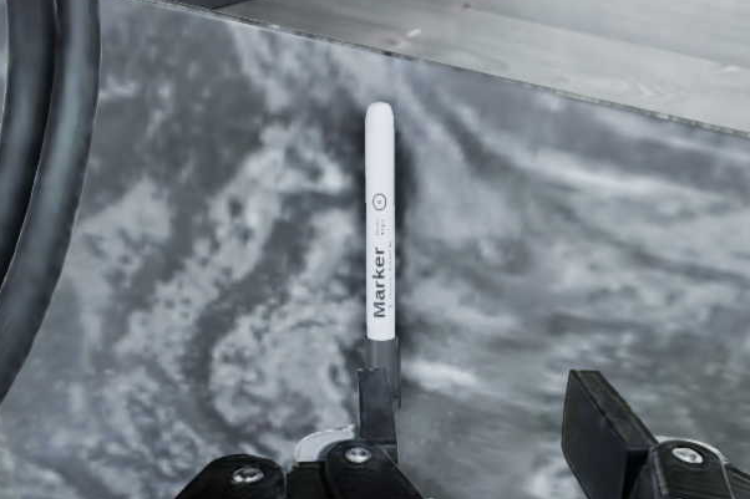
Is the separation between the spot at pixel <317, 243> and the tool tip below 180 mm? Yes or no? yes
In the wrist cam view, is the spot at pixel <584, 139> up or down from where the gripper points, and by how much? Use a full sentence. In the gripper frame, the vertical correction needed to align with the spot at pixel <584, 139> is 49 mm up.
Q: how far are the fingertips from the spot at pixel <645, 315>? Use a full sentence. The spot at pixel <645, 315> is located 147 mm from the end effector's fingertips.
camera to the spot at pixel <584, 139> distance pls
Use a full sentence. The spot at pixel <584, 139> lies at roughly 263 mm from the camera.
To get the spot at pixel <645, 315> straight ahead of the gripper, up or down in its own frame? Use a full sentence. In the gripper's frame, pointing straight at the spot at pixel <645, 315> requires the gripper to move down.
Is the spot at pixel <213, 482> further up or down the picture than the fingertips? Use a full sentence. The spot at pixel <213, 482> is further down in the picture.
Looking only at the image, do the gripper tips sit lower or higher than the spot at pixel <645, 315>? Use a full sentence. In the image, the gripper tips appear lower than the spot at pixel <645, 315>.
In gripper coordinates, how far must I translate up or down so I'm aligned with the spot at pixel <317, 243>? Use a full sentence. In the gripper's own frame, the vertical correction needed to align with the spot at pixel <317, 243> is 11 mm up.
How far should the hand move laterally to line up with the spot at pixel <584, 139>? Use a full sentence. The side-to-side move that centers the gripper on the spot at pixel <584, 139> is 57 mm to the right.
